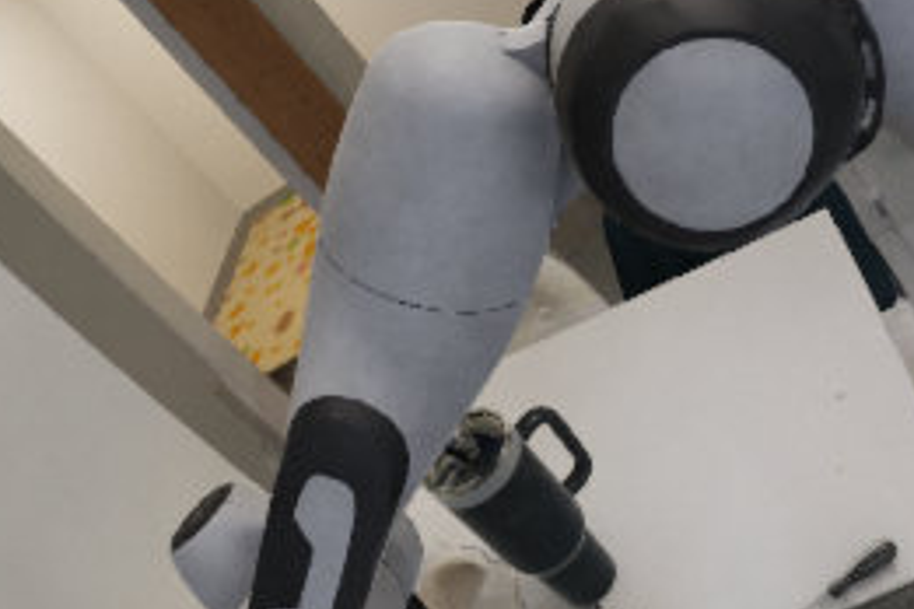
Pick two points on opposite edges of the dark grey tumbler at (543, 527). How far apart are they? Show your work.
Real span ≈ 12.9 cm
Opposite edges: (509, 566), (591, 474)
Span in pixels = sqrt((591 - 509)^2 + (566 - 474)^2) = 123 px
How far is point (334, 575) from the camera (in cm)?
40.9
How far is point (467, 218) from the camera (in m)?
0.336
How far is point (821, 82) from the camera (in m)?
0.229
